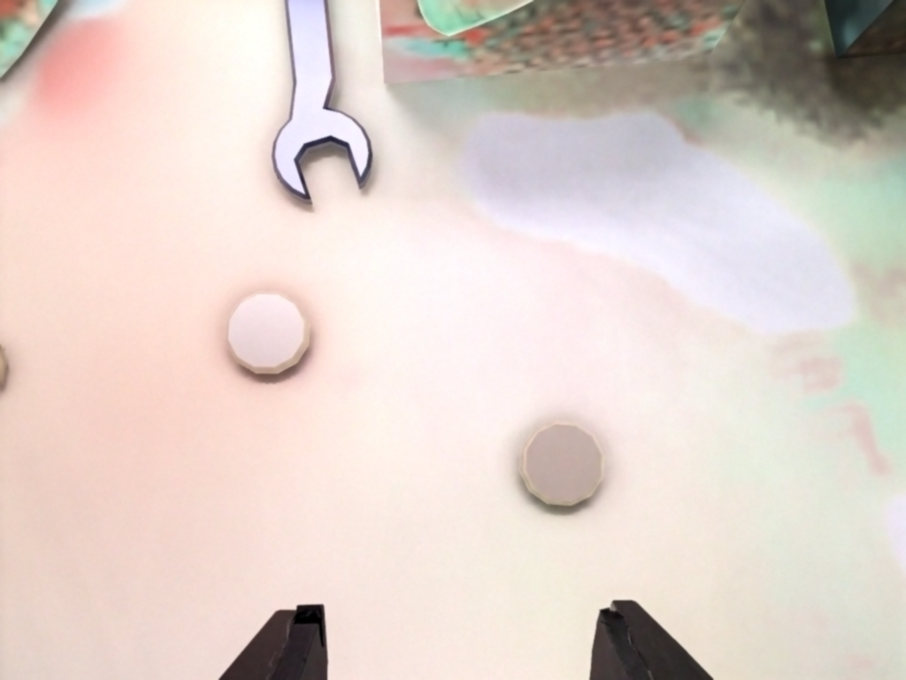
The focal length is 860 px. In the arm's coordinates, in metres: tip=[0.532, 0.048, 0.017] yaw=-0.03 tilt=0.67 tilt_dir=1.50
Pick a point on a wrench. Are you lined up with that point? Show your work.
Wrench: pixel (318, 81)
Spot straight below the gripper: (437, 589)
Gap right in the picture ~ -0.025 m
Gap up in the picture ~ 0.101 m
Picture right, in the arm's axes = (cos(yaw), sin(yaw)) = (cos(-0.03), sin(-0.03)) = (1.000, -0.030)
Picture up, in the arm's axes = (-sin(yaw), cos(yaw)) = (0.030, 1.000)
Move = gap right * picture right + gap up * picture up = -0.025 * (1.000, -0.030) + 0.101 * (0.030, 1.000) = (-0.022, 0.102) m
Target = tip + move = (0.532, 0.048) + (-0.022, 0.102) = (0.510, 0.150) m
Length of the move = sqrt((-0.022)**2 + 0.102**2) = 0.104 m
Lined up (within 0.02 m)? 0.104 >= 0.02, so no
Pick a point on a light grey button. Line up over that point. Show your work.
Light grey button: pixel (561, 466)
Spot straight below the gripper: (437, 589)
Gap right in the picture ~ 0.023 m
Gap up in the picture ~ 0.023 m
Picture right, in the arm's axes = (cos(yaw), sin(yaw)) = (cos(-0.03), sin(-0.03)) = (1.000, -0.030)
Picture up, in the arm's axes = (-sin(yaw), cos(yaw)) = (0.030, 1.000)
Move = gap right * picture right + gap up * picture up = 0.023 * (1.000, -0.030) + 0.023 * (0.030, 1.000) = (0.024, 0.022) m
Target = tip + move = (0.532, 0.048) + (0.024, 0.022) = (0.556, 0.070) m
Length of the move = sqrt(0.024**2 + 0.022**2) = 0.033 m
Lined up before the move (within 0.02 m)? 0.033 >= 0.02, so no
